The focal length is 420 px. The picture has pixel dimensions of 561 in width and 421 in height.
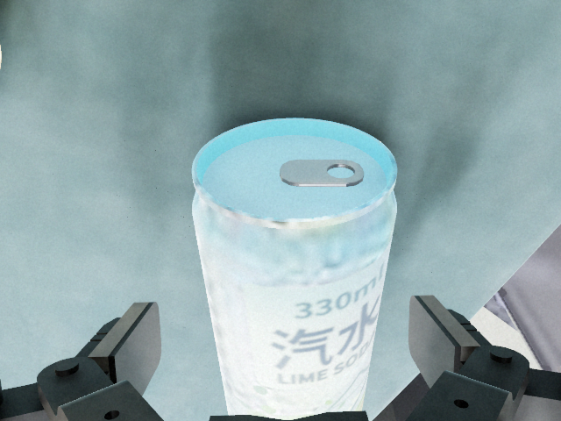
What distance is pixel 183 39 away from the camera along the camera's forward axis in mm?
116

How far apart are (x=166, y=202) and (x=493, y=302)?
1.122 feet

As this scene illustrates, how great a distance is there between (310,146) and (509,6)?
0.217 feet

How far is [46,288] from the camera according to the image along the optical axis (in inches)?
6.81

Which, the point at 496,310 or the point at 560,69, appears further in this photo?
the point at 496,310

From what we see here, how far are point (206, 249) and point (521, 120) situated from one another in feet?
0.351

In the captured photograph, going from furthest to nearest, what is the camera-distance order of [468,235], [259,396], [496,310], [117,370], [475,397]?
1. [496,310]
2. [468,235]
3. [259,396]
4. [117,370]
5. [475,397]

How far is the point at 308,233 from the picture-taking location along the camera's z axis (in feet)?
0.296

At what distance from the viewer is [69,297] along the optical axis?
0.578 ft

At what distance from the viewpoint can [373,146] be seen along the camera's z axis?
116 millimetres

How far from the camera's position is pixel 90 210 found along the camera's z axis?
15.0 cm

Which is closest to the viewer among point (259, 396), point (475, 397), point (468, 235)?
point (475, 397)

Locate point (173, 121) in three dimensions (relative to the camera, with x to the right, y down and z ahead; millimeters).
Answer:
(-33, -28, 130)

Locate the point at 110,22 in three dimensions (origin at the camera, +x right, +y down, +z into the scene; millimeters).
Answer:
(-45, -50, 113)

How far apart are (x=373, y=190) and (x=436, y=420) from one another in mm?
52

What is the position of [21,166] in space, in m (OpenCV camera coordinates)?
(-0.084, -0.014, 0.139)

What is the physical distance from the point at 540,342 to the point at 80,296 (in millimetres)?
307

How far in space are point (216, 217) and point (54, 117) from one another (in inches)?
2.72

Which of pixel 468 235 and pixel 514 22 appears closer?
pixel 514 22

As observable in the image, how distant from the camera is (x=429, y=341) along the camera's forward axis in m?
0.124

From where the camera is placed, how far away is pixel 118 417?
2.92 inches

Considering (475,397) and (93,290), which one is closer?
(475,397)

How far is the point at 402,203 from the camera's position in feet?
0.495
